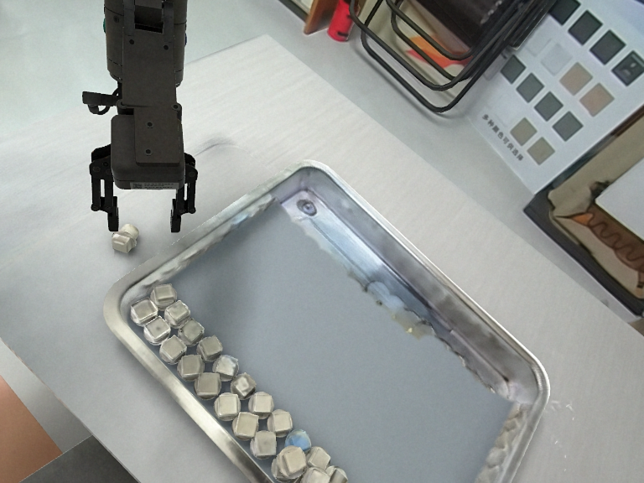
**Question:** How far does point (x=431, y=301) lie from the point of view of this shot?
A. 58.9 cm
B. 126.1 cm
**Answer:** A

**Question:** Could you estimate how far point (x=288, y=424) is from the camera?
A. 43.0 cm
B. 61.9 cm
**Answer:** A

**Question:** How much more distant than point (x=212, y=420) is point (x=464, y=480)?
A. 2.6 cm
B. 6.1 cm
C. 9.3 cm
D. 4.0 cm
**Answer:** C

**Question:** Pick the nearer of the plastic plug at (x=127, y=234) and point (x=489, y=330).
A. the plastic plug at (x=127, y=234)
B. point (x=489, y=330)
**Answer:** A

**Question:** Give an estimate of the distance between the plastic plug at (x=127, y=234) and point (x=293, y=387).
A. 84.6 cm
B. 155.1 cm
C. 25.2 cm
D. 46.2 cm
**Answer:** C

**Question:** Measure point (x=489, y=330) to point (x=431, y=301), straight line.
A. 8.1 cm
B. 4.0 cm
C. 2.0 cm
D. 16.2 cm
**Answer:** A

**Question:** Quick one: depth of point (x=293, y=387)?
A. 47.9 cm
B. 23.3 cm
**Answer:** A

